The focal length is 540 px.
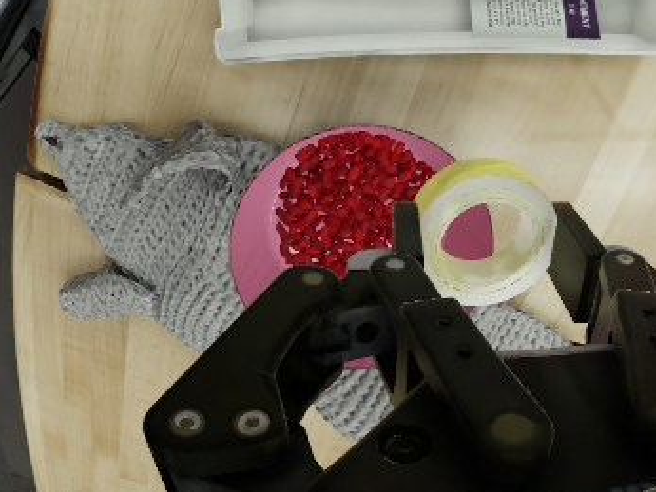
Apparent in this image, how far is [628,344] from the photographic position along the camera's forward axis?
0.083 m

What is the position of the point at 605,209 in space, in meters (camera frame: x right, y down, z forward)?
(0.154, -0.017, 0.271)

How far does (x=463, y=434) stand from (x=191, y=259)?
239 mm

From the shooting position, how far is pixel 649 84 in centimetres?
23.4

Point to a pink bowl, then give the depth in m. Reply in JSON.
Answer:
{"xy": [255, 234], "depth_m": 0.267}

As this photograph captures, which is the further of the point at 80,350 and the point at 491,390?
the point at 80,350

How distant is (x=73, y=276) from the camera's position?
1.087ft

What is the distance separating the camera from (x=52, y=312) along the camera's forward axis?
350 mm

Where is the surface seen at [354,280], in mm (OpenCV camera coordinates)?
(6, 8, 127)

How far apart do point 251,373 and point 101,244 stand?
0.826 feet

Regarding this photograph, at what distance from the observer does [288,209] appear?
0.274m

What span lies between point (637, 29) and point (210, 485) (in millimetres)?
260

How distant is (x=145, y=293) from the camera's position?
1.015 ft

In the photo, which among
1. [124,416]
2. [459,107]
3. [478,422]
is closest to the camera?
[478,422]

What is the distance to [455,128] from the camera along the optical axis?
258 millimetres

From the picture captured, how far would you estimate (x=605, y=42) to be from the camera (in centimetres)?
20.4

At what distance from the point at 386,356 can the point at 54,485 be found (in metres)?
0.505

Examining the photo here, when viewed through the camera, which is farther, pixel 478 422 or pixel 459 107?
pixel 459 107
